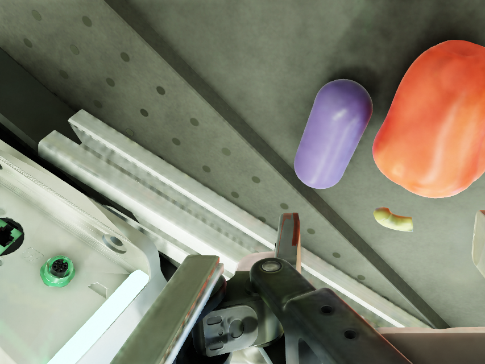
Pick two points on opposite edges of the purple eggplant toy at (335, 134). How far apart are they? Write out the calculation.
True size ≈ 2.8 cm
Opposite edges: (307, 122), (357, 145)
Size in the image = √((357 - 307)² + (145 - 122)²) = 55 px
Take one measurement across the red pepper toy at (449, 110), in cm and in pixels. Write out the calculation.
True size ≈ 6.5 cm
Opposite edges: (412, 192), (480, 45)
Size in the image = √((480 - 412)² + (192 - 45)²) = 162 px
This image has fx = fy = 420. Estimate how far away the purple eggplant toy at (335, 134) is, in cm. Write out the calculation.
Distance from the camera = focal length · true size / size in the image = 420 · 2.8 / 55 = 21.4 cm
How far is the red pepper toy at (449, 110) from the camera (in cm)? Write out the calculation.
Distance from the camera = focal length · true size / size in the image = 420 · 6.5 / 162 = 16.9 cm
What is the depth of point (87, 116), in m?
0.279
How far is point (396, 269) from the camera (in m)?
0.301
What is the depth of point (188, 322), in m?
0.093
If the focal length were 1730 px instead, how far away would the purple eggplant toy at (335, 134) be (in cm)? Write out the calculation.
Distance from the camera = focal length · true size / size in the image = 1730 · 2.8 / 55 = 88.1 cm
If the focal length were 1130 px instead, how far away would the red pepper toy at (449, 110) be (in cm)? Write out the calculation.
Distance from the camera = focal length · true size / size in the image = 1130 · 6.5 / 162 = 45.3 cm
